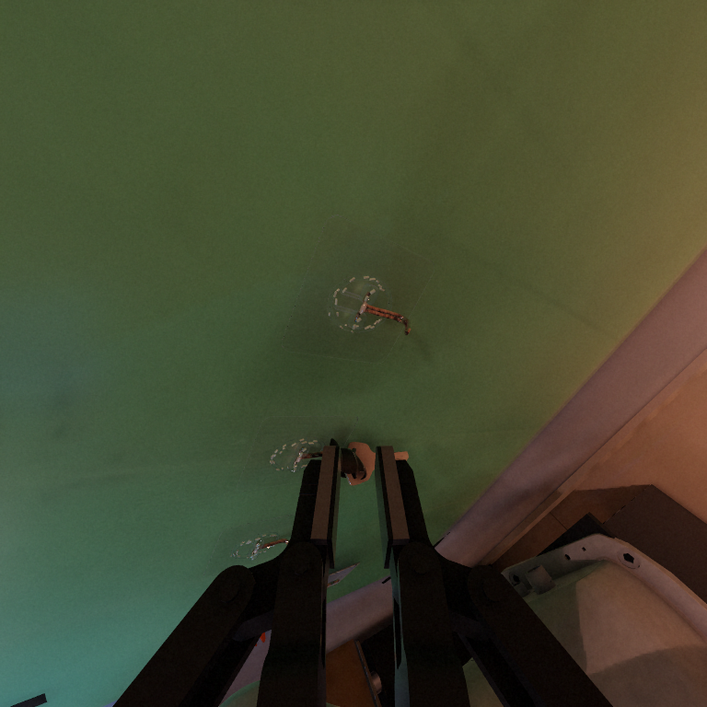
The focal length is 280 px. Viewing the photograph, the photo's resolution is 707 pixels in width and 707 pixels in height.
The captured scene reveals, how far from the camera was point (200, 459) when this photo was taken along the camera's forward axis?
131 millimetres

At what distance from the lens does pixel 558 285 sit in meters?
0.18

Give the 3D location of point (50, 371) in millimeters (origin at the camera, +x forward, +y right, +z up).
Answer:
(85, -93, -5)

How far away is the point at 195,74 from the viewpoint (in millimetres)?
65

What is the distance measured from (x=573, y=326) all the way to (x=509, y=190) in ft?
0.53

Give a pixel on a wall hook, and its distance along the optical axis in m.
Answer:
(260,542), 0.189 m

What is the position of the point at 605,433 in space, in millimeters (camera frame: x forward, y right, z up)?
(601, 547, -173)

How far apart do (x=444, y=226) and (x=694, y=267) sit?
1.176 ft

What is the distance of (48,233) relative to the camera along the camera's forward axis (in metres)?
0.07

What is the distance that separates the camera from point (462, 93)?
0.305 feet

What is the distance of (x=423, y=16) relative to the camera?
0.254 ft

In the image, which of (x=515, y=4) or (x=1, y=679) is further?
(x=1, y=679)

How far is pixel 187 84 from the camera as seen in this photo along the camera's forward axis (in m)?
0.07

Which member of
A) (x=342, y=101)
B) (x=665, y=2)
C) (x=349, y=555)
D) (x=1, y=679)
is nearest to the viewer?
(x=342, y=101)

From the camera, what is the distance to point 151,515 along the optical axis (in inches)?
5.38

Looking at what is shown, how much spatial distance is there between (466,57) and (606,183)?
118mm

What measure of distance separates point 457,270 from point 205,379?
4.87 inches

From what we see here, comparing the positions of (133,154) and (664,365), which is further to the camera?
(664,365)
